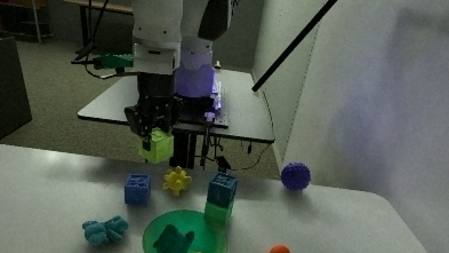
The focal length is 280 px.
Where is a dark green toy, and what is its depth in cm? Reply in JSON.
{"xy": [182, 244], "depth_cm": 51.5}
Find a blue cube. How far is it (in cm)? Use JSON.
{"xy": [138, 191], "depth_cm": 65.4}
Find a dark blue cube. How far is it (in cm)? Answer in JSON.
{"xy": [218, 189], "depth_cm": 61.2}
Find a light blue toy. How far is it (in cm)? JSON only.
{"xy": [101, 229], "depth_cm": 54.3}
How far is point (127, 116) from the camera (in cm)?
53.2
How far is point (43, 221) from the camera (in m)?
0.59
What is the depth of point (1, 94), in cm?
191.4
